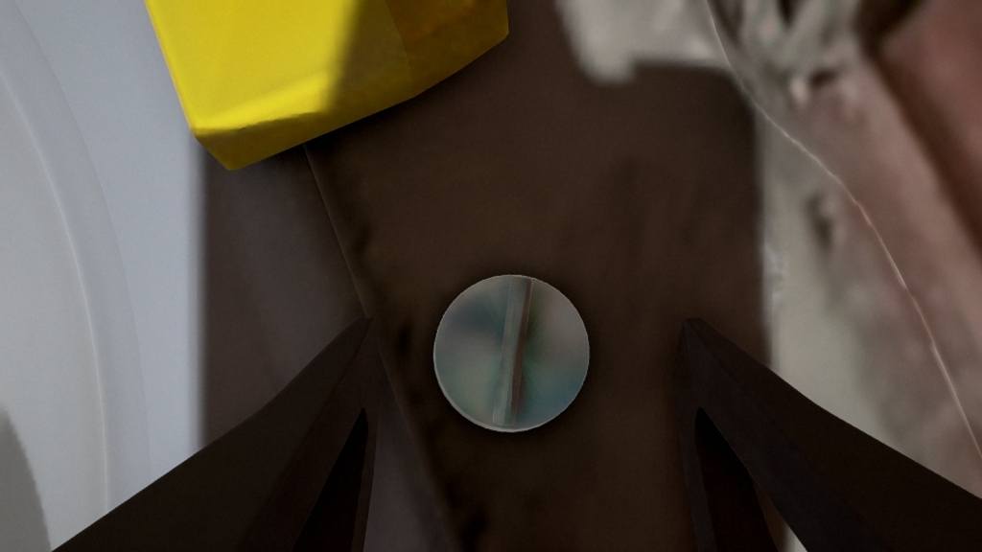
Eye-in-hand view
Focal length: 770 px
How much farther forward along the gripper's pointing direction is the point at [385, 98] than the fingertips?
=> 31 millimeters
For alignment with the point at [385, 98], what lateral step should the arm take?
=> 24 millimeters to the left
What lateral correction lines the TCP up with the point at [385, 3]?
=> 23 millimeters to the left
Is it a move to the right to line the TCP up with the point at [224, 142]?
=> nope
